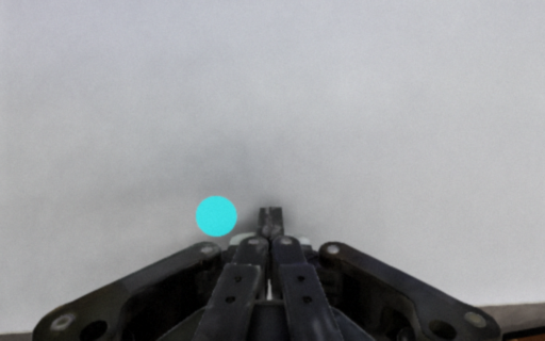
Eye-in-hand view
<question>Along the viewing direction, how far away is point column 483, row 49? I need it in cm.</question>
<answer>15.9</answer>
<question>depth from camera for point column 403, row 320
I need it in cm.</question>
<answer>9.7</answer>
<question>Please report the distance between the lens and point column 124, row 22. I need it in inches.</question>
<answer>6.1</answer>
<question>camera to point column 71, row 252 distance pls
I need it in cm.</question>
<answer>16.5</answer>
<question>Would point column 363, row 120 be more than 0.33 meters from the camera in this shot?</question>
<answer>No</answer>
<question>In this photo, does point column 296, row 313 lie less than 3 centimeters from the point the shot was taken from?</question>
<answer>No</answer>
